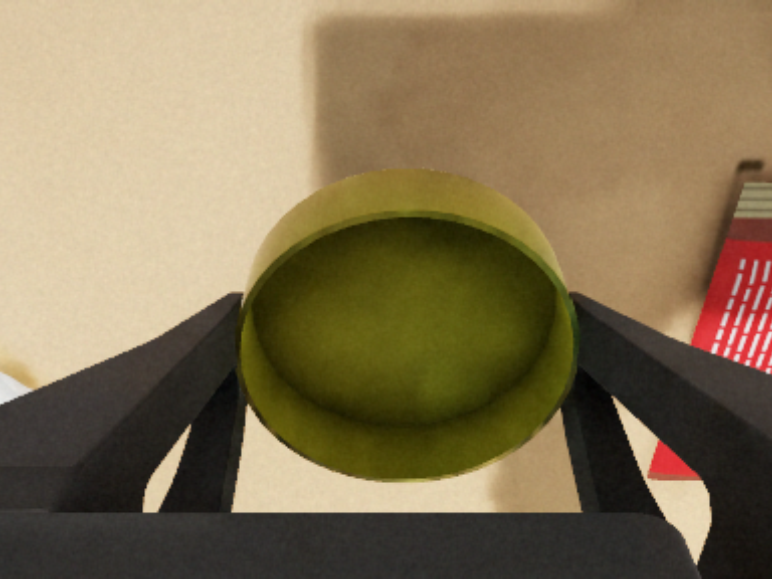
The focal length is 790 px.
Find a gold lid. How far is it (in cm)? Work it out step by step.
Location: (342, 310)
Opposite edges: (235, 325), (579, 325)
Size in the image = 579 - 235 = 344 px
True size ≈ 5.8 cm
Distance = focal length * true size / size in the image = 790 * 5.8 / 344 = 13.3 cm
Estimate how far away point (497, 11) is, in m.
0.169
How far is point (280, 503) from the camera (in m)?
0.256
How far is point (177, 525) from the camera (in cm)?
6.2
